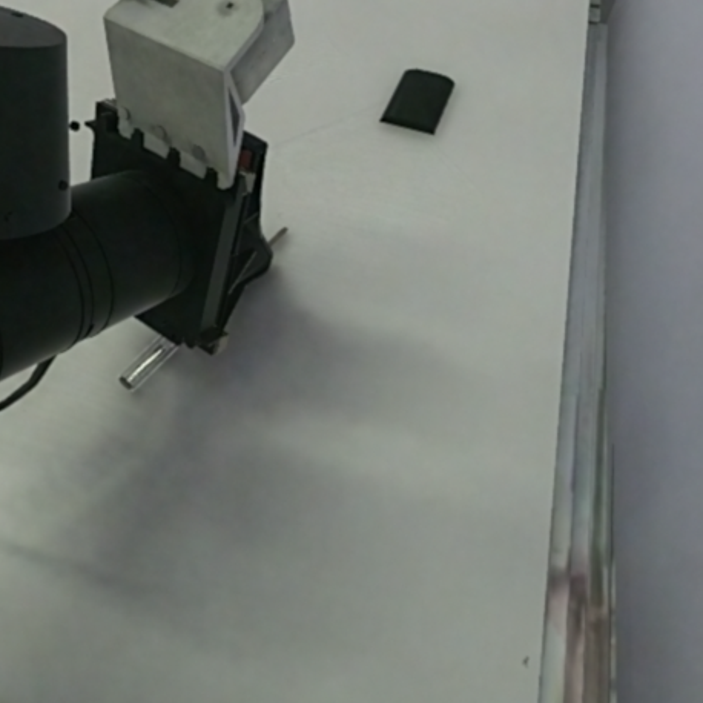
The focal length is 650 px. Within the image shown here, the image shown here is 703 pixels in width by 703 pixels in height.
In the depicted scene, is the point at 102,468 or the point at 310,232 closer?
the point at 102,468

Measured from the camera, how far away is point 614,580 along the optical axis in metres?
0.346

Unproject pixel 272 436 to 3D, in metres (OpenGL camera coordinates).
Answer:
(-0.040, -0.041, -0.322)

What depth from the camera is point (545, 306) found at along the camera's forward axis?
14.96 inches

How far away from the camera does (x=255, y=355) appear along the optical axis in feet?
1.136

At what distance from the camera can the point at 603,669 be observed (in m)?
0.332

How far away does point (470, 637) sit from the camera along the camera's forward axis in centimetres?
28.3

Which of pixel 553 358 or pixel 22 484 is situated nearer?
pixel 22 484

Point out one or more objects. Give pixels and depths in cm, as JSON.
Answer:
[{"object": "black battery cover", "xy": [421, 111], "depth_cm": 45.6}, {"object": "screwdriver", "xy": [137, 367], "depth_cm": 32.1}]

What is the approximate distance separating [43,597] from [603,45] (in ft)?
2.098

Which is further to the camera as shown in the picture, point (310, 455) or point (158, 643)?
point (310, 455)

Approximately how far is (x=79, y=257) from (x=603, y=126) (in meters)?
0.479

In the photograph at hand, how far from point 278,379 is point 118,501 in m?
0.098

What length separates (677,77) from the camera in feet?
1.378

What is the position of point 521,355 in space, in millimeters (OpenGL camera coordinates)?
(89, -1, -361)

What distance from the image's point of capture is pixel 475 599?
0.291 m

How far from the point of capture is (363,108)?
467mm

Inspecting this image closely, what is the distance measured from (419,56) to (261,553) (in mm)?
400
